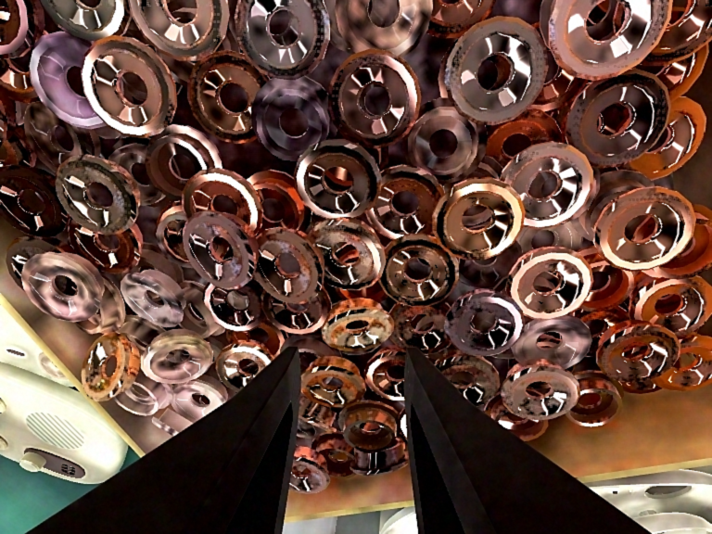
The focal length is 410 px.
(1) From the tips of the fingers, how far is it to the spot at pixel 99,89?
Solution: around 3.6 inches
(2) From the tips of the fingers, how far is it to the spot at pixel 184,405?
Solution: around 2.8 inches
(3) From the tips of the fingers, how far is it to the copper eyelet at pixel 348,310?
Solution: around 0.6 inches
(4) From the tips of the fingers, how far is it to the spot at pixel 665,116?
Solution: around 3.7 inches
